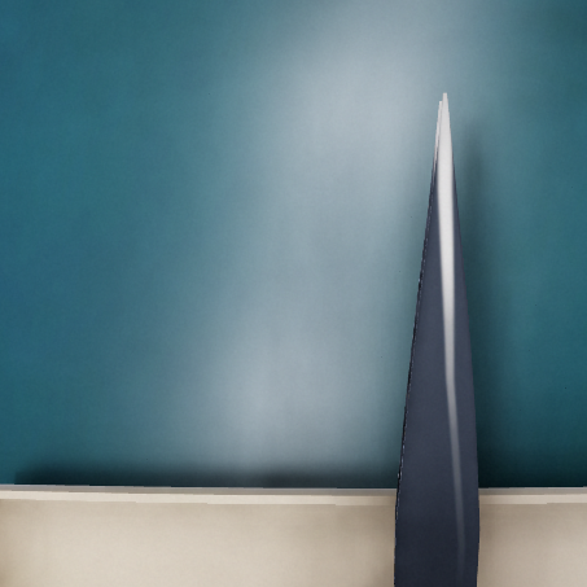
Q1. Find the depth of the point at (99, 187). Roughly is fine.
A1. 9 cm

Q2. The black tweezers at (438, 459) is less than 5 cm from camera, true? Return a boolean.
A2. False

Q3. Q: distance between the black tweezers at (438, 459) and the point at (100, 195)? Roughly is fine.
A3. 6 cm

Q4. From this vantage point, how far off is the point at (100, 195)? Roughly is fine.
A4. 9 cm

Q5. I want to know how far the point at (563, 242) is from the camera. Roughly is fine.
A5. 8 cm

